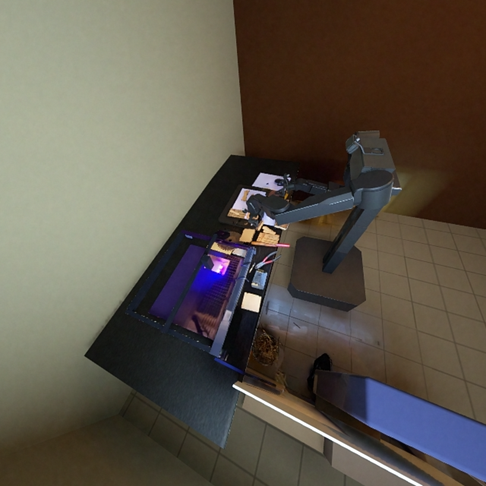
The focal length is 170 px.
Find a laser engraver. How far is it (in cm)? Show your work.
Position in the image: (239, 283)
Endpoints: (172, 334), (218, 230)
Span in the image = sqrt((218 - 172)^2 + (334 - 230)^2) = 114 px
Physical span: about 63.2 cm
Depth = focal length * physical span / span in the image = 170 * 63.2 / 114 = 94.2 cm
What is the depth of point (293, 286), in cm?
147.2
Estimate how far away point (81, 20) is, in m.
0.60
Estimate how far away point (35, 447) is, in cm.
78.4
